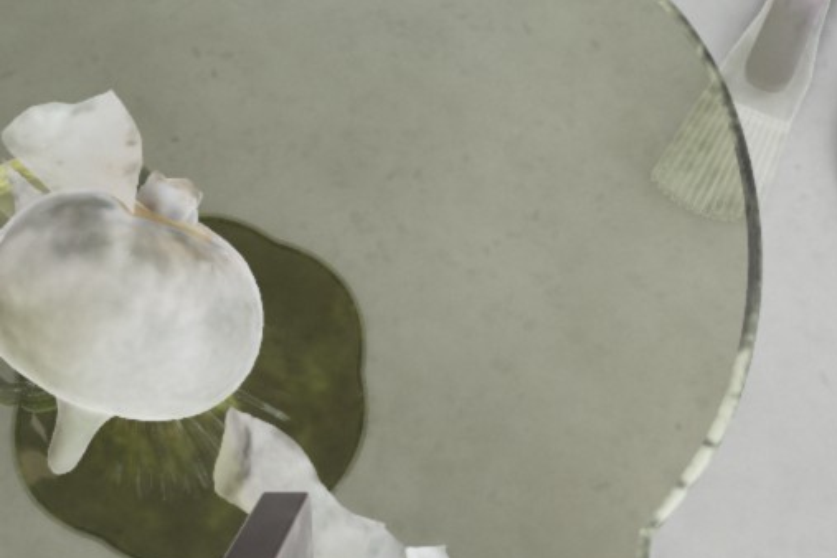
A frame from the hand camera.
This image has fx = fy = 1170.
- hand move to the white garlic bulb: Left: 8.5cm; up: 3.8cm; forward: 2.8cm
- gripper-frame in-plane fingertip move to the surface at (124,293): Left: 8.0cm; up: 3.1cm
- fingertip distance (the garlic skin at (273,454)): 8.3cm
